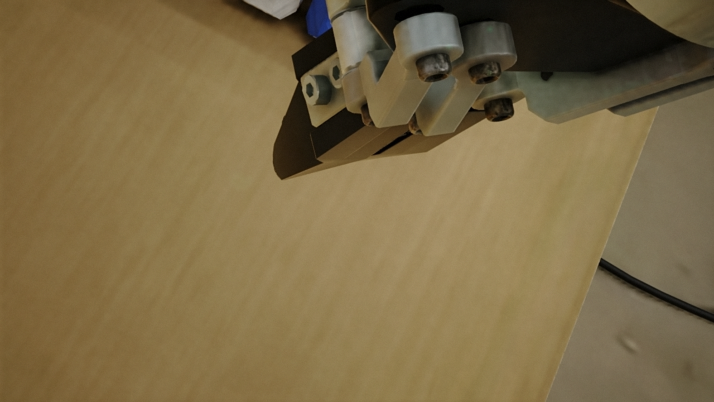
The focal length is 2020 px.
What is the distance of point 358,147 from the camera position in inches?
15.03

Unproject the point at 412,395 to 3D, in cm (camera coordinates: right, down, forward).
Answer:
(1.3, 4.6, 47.6)

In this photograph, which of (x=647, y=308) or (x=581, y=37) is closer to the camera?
(x=581, y=37)

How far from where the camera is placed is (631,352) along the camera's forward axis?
4.968ft

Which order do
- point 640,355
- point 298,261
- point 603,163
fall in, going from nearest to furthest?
point 298,261 → point 603,163 → point 640,355

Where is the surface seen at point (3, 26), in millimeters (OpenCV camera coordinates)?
(-89, -44, 510)

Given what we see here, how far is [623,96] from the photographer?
0.353 metres

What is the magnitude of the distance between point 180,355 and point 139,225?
0.124 ft

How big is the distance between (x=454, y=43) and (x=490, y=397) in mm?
193

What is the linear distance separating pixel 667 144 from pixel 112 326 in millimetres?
1251

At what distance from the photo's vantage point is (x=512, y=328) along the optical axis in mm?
499

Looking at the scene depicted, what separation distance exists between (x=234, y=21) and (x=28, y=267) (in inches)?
4.10

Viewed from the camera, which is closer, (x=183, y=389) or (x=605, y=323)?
(x=183, y=389)

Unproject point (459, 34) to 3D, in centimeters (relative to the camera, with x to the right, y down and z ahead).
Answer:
(1.5, -2.5, 30.6)

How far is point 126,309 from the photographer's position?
1.529 feet

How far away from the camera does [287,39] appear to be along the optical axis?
538mm

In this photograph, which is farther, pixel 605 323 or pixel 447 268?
pixel 605 323

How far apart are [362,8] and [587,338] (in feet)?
3.870

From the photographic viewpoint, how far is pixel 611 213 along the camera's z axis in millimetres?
535

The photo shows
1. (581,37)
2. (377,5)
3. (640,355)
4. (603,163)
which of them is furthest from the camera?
(640,355)

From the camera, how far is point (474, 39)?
312 mm

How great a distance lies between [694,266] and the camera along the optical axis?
5.223 feet

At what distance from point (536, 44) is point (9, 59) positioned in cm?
20.6
